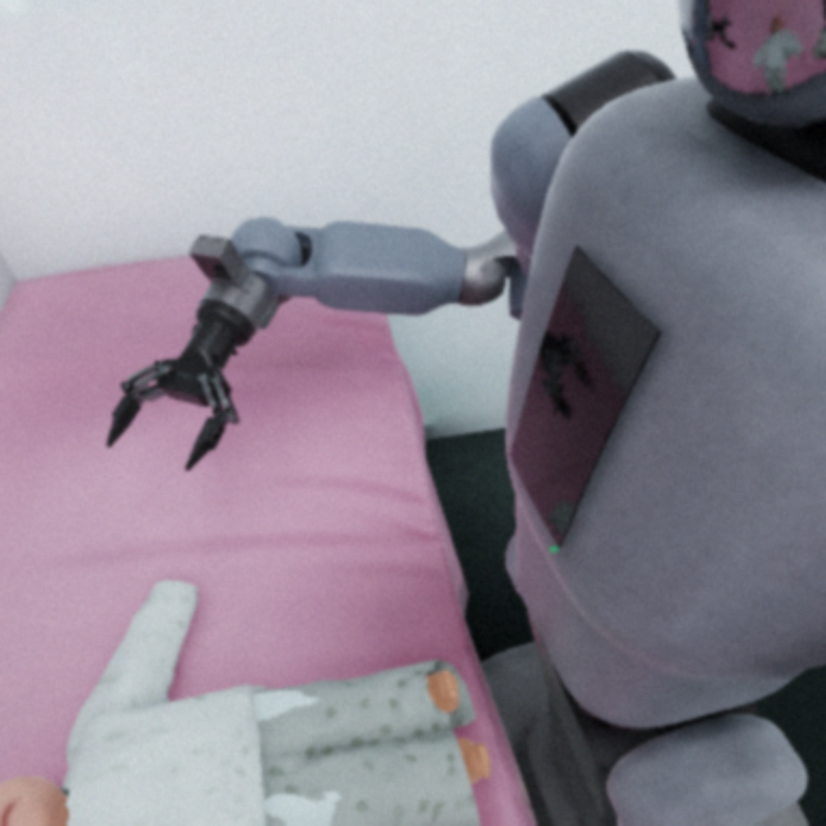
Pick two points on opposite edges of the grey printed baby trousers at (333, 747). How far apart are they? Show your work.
Physical size ≈ 18.4 cm
Opposite edges: (260, 750), (457, 742)
Apparent size = sqrt((457 - 260)^2 + (750 - 742)^2) = 197 px
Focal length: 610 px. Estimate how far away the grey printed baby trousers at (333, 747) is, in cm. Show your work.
Distance = focal length * physical size / apparent size = 610 * 18.4 / 197 = 57.0 cm
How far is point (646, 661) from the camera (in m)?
0.329
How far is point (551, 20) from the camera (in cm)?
114.1
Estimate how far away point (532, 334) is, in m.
0.344
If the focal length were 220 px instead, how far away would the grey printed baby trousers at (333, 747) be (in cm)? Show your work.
Distance = focal length * physical size / apparent size = 220 * 18.4 / 197 = 20.5 cm
